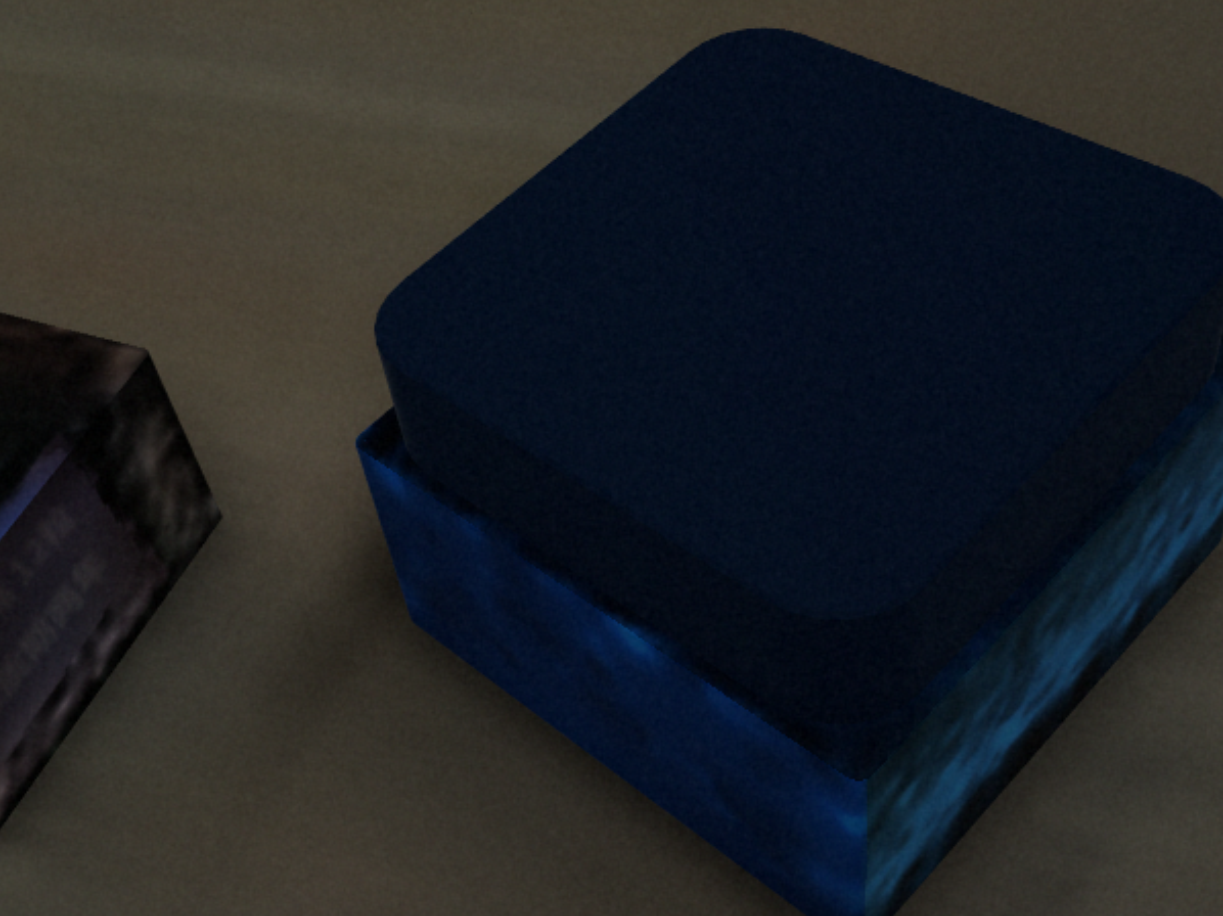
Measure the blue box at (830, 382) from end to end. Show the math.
True size: about 7.5 cm
Endpoints: (566, 735), (1028, 118)
Size in the image = sqrt((1028 - 566)^2 + (735 - 118)^2) = 771 px
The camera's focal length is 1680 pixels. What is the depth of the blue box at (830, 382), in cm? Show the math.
Depth = focal length * true size / size in the image = 1680 * 7.5 / 771 = 16.3 cm
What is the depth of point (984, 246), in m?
0.151
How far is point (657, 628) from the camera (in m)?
0.150
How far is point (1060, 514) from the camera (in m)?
0.143
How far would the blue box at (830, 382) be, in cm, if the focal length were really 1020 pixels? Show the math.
Depth = focal length * true size / size in the image = 1020 * 7.5 / 771 = 9.9 cm
